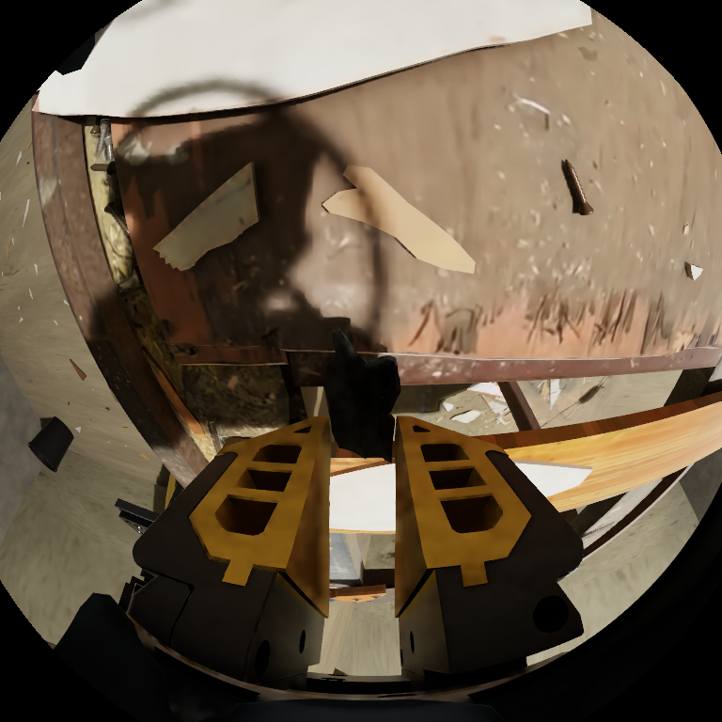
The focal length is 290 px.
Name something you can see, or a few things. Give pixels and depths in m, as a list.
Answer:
- pale scrap chip (226, 208): 0.078 m
- wood scrap (432, 244): 0.085 m

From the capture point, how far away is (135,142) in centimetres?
6.2

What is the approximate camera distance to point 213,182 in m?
0.075

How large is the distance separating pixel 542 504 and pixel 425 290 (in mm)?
75

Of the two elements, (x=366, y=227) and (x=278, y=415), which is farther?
(x=278, y=415)

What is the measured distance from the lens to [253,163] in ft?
0.234

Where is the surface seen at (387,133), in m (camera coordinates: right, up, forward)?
(0.008, 0.067, 0.067)

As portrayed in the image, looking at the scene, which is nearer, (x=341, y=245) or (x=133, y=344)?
(x=341, y=245)

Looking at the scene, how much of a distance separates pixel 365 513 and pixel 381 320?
129 millimetres

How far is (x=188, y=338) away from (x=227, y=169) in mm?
72

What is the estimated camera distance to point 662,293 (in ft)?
0.278

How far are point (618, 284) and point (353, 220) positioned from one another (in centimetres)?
11.3

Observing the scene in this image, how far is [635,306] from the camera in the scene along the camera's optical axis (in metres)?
0.091

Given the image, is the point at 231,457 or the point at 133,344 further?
the point at 133,344

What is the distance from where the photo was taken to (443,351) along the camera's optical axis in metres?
0.111

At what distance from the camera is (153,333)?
0.378ft

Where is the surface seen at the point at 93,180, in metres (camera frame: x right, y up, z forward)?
(-0.117, 0.079, 0.070)

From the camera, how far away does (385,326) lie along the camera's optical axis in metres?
0.106
